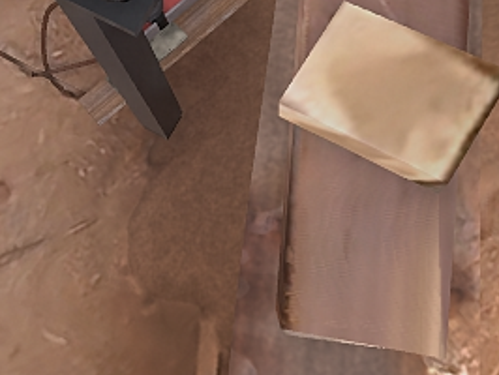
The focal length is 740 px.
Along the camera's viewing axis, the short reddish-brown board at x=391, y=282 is 53.2 cm out.
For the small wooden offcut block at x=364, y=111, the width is 13.4 cm.
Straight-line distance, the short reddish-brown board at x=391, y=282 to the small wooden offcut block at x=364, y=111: 12.4 cm.
